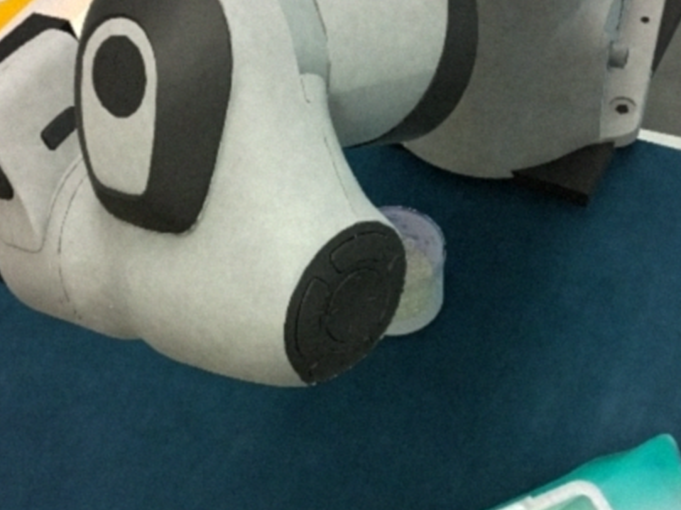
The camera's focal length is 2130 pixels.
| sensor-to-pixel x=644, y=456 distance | 1.11m. |
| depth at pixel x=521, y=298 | 1.23m. |
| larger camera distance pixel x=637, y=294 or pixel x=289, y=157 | Pixel x=637, y=294. |
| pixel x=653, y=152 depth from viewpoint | 1.30m. |
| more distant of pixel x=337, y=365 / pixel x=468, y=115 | Pixel x=468, y=115. |
